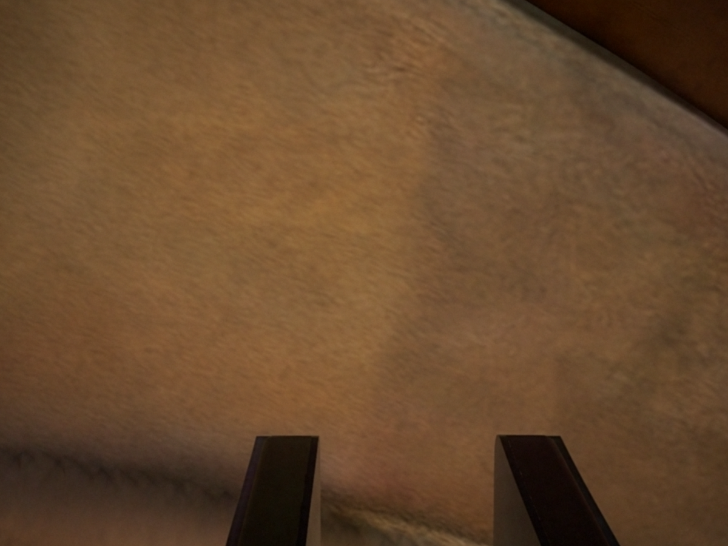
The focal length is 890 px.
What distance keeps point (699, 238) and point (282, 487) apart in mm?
140

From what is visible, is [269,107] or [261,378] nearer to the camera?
[269,107]

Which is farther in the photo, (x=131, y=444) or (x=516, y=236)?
(x=131, y=444)

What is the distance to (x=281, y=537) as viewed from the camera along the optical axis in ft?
0.271

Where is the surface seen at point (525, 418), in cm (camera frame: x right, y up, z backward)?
(4.1, -3.7, -22.6)

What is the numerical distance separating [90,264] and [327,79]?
79mm

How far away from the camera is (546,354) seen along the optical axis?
21.8cm

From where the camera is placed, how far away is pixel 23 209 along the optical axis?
221 millimetres

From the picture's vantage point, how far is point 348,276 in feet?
0.715

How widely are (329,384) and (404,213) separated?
2.02 inches

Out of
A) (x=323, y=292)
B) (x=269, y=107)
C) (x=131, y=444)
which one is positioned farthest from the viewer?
(x=131, y=444)

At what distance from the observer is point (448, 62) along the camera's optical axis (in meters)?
0.191

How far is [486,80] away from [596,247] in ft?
0.154

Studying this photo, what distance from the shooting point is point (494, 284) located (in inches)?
8.39

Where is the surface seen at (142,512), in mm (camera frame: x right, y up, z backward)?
(-59, -64, -238)

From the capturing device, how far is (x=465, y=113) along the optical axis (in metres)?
0.197

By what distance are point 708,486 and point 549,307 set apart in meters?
0.065

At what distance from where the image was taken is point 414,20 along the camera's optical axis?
0.624 feet

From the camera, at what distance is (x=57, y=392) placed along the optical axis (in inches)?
9.52

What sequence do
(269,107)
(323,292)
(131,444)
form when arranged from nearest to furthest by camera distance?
(269,107) → (323,292) → (131,444)

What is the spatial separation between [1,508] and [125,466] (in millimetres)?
33

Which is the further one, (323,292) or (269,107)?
(323,292)

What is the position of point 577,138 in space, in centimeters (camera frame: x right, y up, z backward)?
(4.7, 3.0, -19.6)
